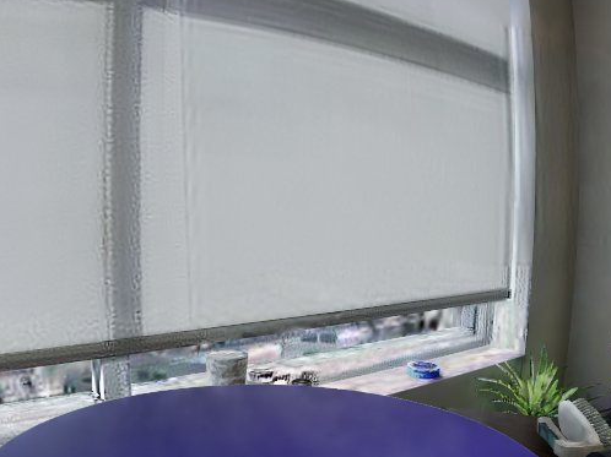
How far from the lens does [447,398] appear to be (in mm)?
1497

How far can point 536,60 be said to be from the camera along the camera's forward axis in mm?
1729

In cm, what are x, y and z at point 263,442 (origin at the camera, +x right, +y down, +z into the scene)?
(-0.6, 3.5, 9.0)

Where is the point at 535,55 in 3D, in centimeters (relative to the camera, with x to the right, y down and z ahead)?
(72.8, -55.8, 172.4)

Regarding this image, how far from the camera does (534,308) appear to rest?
176.7 cm

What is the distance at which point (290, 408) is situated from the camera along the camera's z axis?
108 millimetres

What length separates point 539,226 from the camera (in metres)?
1.75

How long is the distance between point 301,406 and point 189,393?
2.3 centimetres

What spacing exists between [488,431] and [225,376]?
1.00 meters

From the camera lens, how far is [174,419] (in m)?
0.10

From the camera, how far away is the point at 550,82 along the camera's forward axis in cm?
178.6

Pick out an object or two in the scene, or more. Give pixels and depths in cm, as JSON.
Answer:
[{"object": "potted plant", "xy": [537, 411], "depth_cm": 159.3}]

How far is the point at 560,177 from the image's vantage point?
183.8 centimetres
